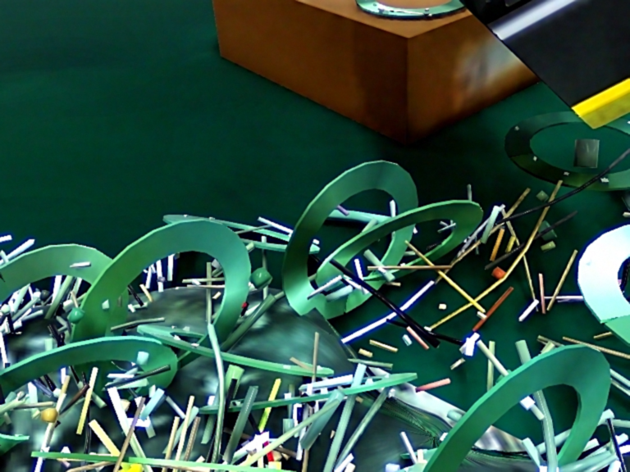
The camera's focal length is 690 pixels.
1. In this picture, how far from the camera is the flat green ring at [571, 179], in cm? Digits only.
27.4
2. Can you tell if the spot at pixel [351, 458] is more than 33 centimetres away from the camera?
No.
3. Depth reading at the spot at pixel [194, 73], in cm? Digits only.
49.6
